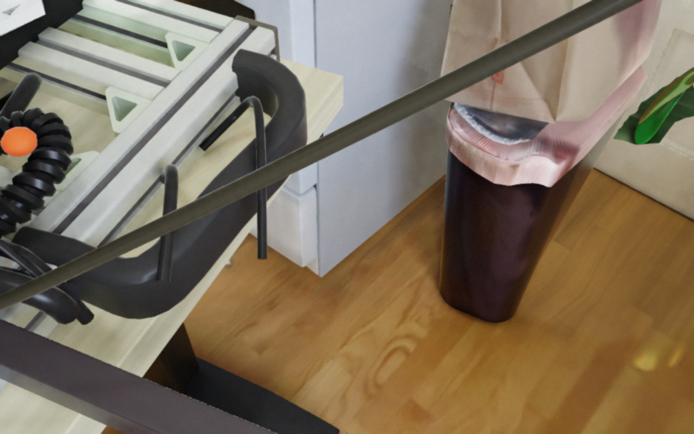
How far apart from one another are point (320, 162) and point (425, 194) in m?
0.502

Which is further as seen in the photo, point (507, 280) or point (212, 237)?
point (507, 280)

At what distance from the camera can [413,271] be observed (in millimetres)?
1441

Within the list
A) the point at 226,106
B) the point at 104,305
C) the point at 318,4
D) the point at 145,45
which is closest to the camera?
the point at 104,305

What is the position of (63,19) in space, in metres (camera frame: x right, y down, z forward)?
(-0.229, -0.159, 0.519)

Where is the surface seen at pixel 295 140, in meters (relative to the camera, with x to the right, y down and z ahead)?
(-0.036, -0.053, 0.441)

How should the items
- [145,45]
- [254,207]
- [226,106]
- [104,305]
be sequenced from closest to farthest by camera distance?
[104,305], [254,207], [226,106], [145,45]

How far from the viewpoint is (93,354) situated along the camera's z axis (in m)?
0.368

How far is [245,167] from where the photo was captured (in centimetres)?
40.8

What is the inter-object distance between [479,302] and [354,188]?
1.129ft

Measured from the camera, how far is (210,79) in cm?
46.9

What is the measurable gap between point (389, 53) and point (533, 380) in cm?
69.4

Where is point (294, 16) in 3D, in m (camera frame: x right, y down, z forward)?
(-0.073, -0.277, 0.891)

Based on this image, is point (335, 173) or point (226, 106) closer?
point (226, 106)

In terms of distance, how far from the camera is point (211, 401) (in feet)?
3.536

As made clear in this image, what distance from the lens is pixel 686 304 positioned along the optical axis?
1388 mm

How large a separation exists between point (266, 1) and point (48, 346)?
27.45 inches

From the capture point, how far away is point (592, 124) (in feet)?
3.311

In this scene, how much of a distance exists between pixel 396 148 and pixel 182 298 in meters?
0.992

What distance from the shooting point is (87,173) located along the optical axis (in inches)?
16.08

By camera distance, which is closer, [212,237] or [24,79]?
[212,237]

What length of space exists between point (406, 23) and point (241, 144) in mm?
706

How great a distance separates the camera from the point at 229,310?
137.7cm
